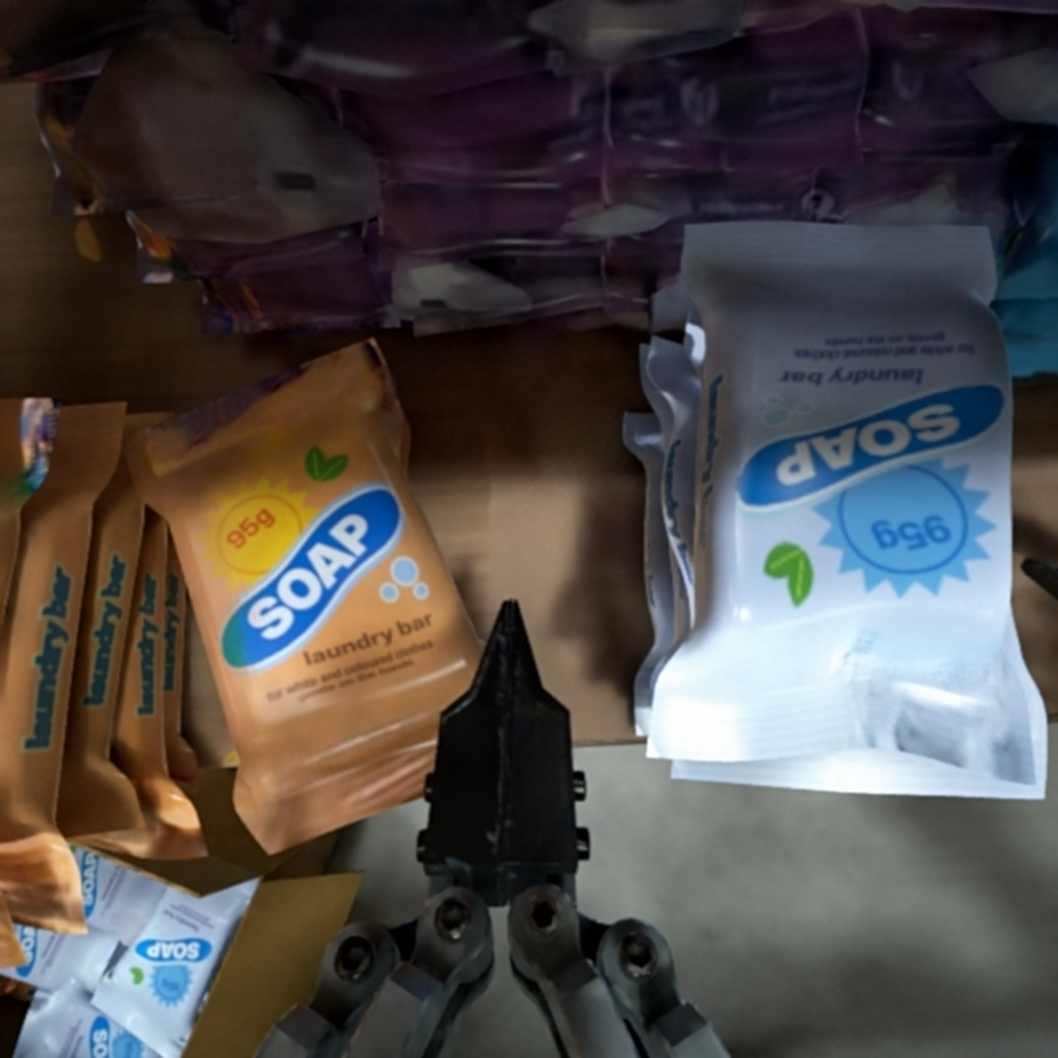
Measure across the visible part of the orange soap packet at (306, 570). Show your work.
True size ≈ 14.2 cm
Edge pixels: (245, 387), (386, 809)
Size in the image = sqrt((386 - 245)^2 + (809 - 387)^2) = 445 px
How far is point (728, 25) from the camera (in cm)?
15.7
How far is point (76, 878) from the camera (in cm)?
15.0
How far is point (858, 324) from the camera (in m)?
0.15
